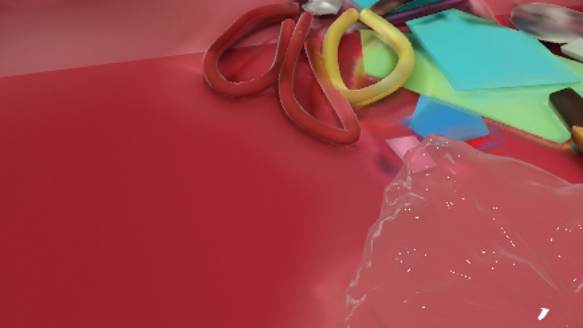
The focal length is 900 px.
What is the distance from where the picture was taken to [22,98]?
1.775ft

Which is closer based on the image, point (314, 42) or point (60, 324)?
point (60, 324)

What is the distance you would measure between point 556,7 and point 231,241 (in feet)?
0.95

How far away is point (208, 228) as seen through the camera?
1.465 feet

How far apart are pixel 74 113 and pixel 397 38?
0.659 feet

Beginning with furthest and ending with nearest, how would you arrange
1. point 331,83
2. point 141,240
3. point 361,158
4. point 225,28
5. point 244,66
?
point 225,28, point 244,66, point 331,83, point 361,158, point 141,240

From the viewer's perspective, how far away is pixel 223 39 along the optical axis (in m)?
0.57

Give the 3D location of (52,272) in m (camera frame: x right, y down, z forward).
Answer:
(-0.112, 0.051, 0.428)

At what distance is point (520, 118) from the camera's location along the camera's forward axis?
19.78 inches

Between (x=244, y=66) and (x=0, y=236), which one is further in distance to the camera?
(x=244, y=66)

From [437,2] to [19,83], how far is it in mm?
280

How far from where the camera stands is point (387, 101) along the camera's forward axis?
1.720 ft

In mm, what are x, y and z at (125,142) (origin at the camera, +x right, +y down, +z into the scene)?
(-93, -12, 503)

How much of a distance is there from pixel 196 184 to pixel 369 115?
0.11m

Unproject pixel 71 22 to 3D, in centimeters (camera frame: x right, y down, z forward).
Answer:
(-14.8, -9.6, 61.0)

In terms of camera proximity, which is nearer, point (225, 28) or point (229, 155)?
point (229, 155)

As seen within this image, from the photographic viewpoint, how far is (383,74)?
0.54 meters

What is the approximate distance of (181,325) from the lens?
15.70 inches

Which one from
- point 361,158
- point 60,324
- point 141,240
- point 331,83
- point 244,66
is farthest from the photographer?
point 244,66

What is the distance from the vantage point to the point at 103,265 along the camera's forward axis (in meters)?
0.43

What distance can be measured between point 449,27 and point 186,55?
17.0 cm

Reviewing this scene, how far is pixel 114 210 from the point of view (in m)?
0.46

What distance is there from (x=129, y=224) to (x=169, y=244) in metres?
0.03
